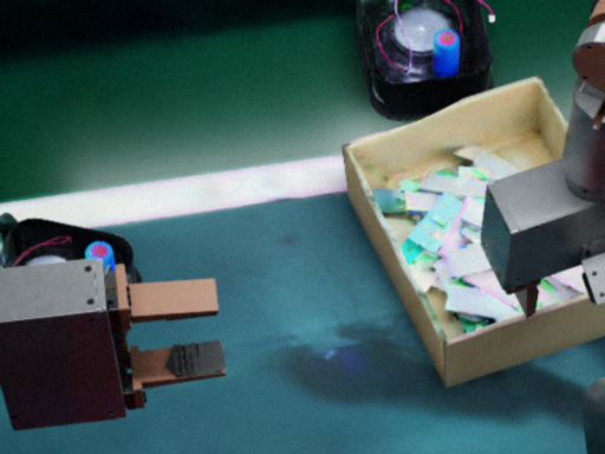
the point at (596, 153) vs the point at (117, 10) farther ... The point at (117, 10)
the point at (591, 168) vs the point at (520, 106) farther ... The point at (520, 106)
the point at (486, 329) vs the point at (298, 11) farther ... The point at (298, 11)
